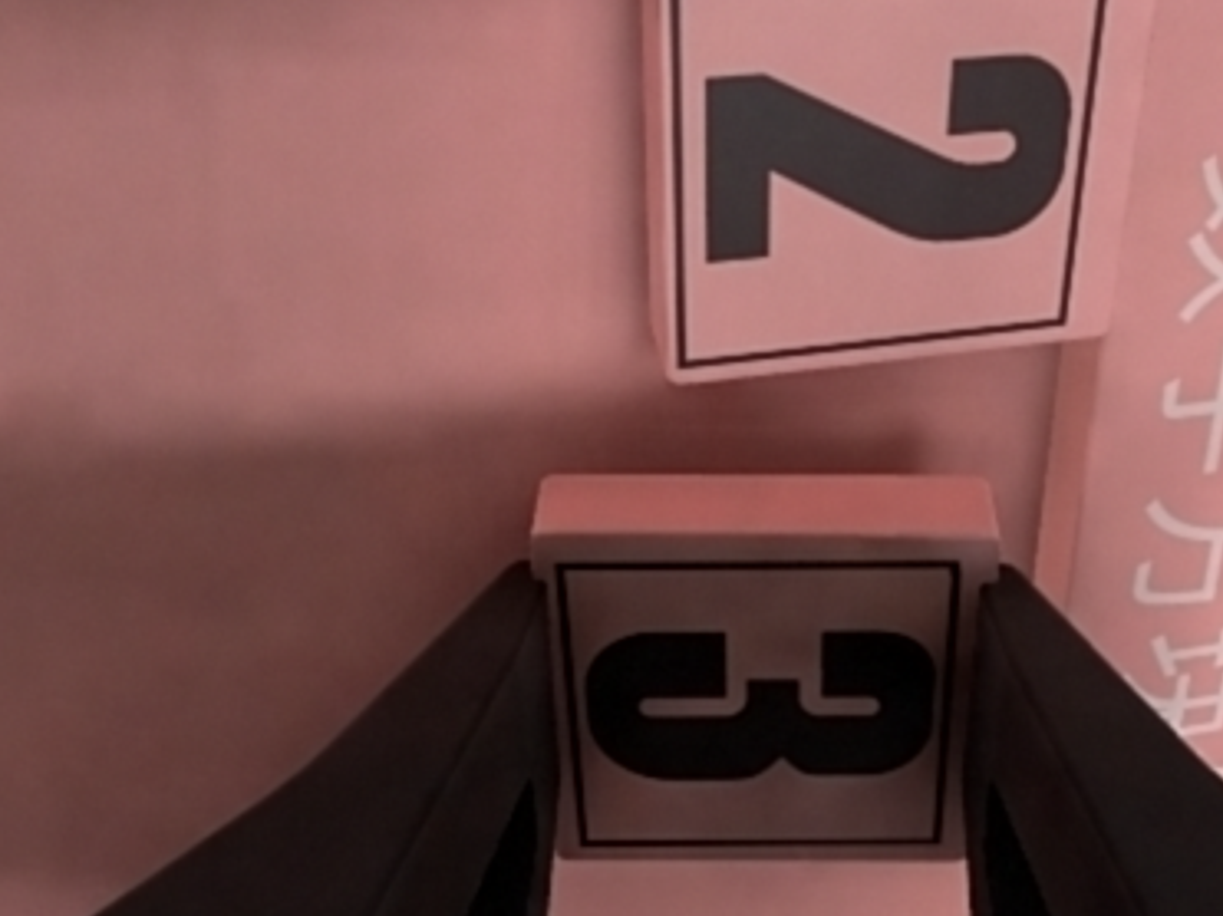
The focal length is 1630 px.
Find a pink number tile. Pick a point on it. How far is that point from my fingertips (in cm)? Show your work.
Where the fingertips would meet: at (763, 631), depth ≈ 11.4 cm
Pink number tile: at (786, 696), depth ≈ 11.0 cm
Forward = object depth − fingertip depth = 11.0 − 11.4 = -0.4 cm
Right of the fingertips ≈ 0.2 cm
Down from the fingertips ≈ 0.4 cm
Straight-line distance = √(forward² + right² + down²) = √((-0.4)² + 0.2² + 0.4²) = 0.6 cm
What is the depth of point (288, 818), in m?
0.07
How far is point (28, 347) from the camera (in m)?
0.10
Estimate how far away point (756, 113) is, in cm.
9.4
